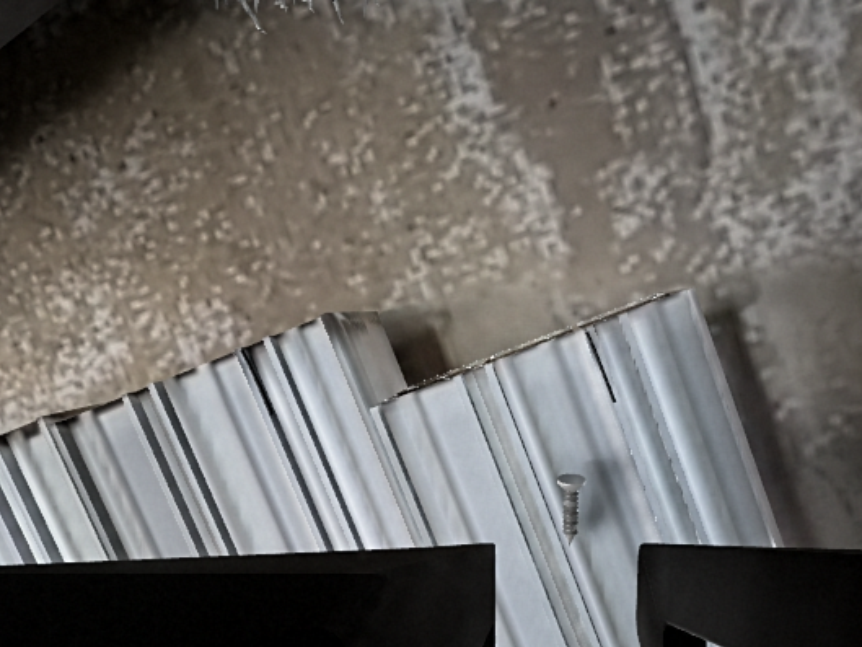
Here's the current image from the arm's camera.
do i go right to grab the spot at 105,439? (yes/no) no
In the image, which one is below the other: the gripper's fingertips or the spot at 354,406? the gripper's fingertips
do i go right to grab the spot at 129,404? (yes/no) no
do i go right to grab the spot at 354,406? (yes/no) no
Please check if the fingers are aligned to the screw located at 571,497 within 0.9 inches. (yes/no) yes
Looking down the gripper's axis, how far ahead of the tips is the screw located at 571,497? 63 millimetres
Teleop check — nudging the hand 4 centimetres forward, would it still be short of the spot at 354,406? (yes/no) yes
